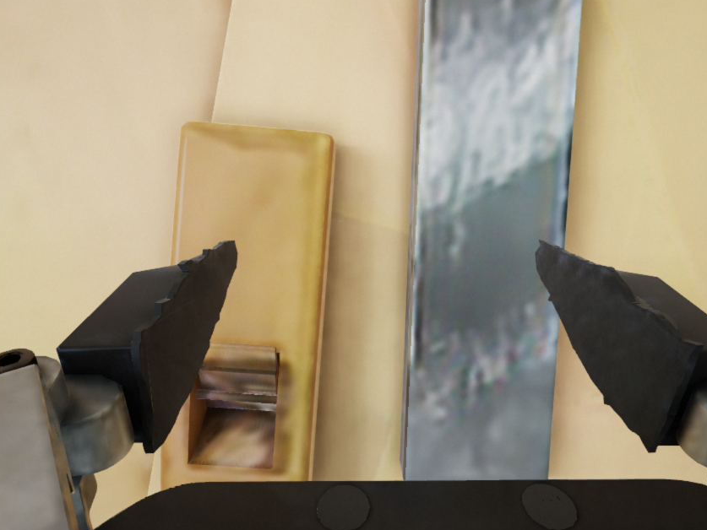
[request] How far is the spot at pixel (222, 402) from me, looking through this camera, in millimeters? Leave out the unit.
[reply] 184
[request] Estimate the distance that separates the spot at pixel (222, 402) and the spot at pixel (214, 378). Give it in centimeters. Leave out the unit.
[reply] 1.5
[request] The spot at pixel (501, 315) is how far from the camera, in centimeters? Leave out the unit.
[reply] 17.5
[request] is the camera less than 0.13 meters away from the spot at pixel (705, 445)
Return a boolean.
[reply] true
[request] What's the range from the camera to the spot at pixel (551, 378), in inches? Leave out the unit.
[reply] 7.0
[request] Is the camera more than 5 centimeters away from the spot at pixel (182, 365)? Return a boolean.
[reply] true
